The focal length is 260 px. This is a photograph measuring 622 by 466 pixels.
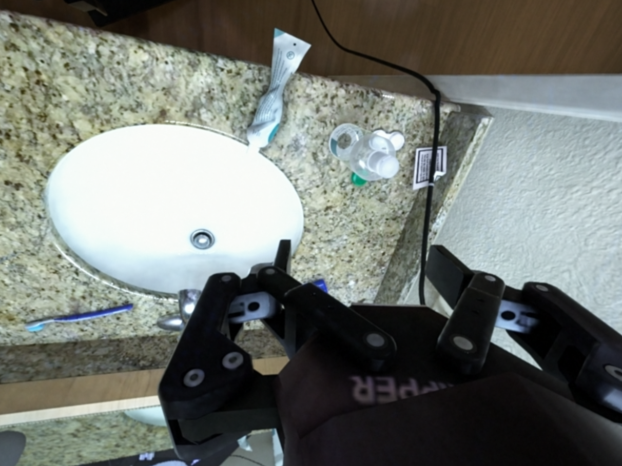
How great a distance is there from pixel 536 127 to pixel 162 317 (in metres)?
0.720

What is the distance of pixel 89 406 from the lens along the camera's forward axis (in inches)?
16.93

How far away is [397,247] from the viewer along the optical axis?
58.7cm

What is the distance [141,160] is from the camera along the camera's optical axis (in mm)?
482

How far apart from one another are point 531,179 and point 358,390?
0.418m

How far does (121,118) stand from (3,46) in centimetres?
12.4

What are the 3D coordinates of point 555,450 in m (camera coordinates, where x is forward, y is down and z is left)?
(0.032, 0.027, -0.030)

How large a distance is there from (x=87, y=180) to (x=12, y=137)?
12.7 centimetres

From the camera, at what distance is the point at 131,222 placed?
1.811 ft

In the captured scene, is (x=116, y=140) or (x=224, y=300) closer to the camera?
(x=224, y=300)

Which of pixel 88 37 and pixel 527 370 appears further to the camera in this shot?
pixel 88 37

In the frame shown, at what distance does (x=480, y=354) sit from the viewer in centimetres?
7.1

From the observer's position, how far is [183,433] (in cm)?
6.7

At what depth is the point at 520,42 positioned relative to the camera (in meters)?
1.250

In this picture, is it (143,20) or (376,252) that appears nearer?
(376,252)

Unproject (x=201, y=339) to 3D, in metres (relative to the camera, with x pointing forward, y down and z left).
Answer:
(0.077, 0.033, 0.034)

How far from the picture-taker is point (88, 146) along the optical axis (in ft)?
1.351
